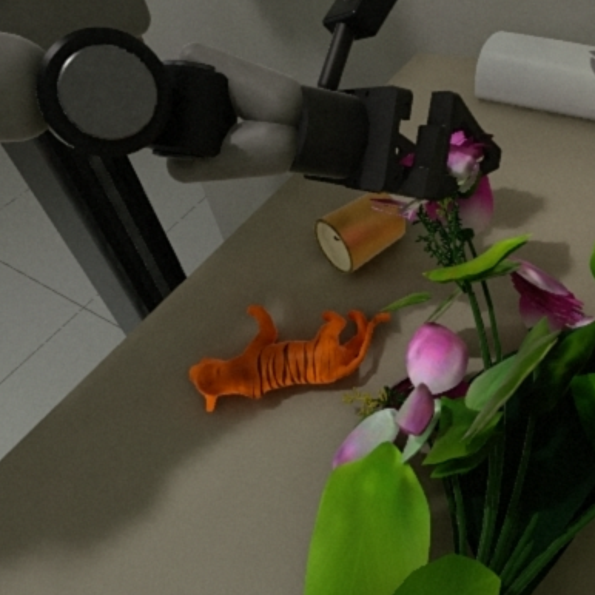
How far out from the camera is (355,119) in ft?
1.11

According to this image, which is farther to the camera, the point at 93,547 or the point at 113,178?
the point at 113,178

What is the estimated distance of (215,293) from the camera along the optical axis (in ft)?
1.62

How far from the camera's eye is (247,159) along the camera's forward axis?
1.091 feet

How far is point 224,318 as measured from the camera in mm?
472

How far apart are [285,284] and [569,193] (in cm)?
26.6

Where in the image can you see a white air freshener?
(549,73)

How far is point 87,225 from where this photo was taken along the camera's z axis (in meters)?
0.76

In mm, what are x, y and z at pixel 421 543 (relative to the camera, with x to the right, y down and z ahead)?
(55, 105, 257)

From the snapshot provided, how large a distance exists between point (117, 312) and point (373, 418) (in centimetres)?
69.8

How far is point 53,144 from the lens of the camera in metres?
0.66

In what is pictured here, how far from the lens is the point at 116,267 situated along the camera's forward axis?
819 millimetres

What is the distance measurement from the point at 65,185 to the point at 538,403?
2.045 feet

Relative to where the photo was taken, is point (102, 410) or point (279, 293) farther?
point (279, 293)

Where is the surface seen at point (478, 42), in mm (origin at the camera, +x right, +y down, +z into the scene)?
(233, -329, 672)

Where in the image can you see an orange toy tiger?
(218, 378)

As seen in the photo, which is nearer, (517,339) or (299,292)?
(517,339)

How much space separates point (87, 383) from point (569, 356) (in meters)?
0.35

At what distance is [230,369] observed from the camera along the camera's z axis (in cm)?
39.9
